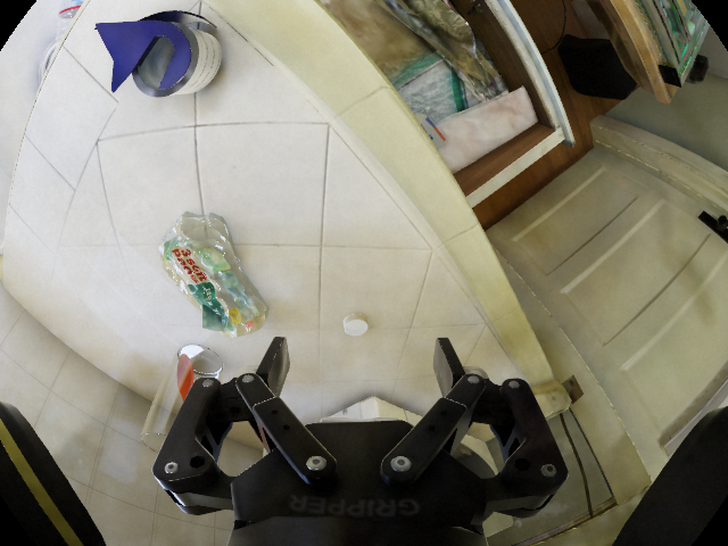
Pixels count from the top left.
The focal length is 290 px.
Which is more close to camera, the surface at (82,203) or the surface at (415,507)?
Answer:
The surface at (415,507) is nearer the lens.
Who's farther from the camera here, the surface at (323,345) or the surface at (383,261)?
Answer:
My answer is the surface at (323,345).
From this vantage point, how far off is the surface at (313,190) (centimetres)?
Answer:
About 23.3 centimetres.
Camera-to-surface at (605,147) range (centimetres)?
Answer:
It's roughly 103.1 centimetres from the lens.
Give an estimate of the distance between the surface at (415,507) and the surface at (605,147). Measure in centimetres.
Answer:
It's about 169.8 centimetres.
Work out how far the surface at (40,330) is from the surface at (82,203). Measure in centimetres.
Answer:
Somewhere around 28.9 centimetres.
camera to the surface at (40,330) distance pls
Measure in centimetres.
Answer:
The surface at (40,330) sits about 25.3 centimetres away.
